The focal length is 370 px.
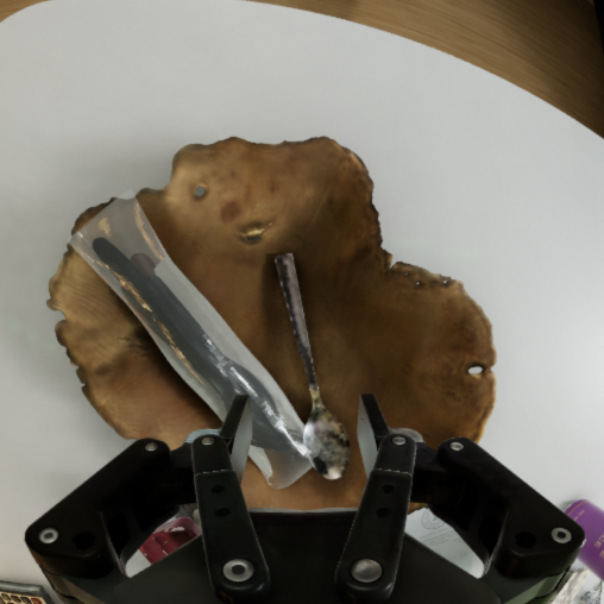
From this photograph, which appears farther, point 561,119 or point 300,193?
point 561,119

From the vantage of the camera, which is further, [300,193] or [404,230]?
[404,230]

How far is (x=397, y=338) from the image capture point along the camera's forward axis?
24.7cm

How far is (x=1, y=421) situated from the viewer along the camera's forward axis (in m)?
0.24

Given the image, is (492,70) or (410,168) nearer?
(410,168)

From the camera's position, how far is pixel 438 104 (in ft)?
0.89

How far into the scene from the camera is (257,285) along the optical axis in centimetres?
25.2

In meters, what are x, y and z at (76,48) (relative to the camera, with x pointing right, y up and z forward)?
(-0.202, 0.227, 0.233)

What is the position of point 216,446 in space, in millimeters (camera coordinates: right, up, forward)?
(-27, -46, 109)

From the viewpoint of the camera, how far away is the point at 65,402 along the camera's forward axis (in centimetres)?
25.0

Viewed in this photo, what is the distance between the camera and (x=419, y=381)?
24.9cm

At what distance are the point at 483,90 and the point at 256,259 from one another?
26.2 centimetres

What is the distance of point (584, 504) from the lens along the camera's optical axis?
0.979 feet

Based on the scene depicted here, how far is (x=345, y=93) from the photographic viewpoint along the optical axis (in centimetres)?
26.3

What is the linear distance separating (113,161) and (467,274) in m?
0.30

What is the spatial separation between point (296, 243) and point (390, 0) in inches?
51.80

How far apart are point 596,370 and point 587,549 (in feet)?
0.66
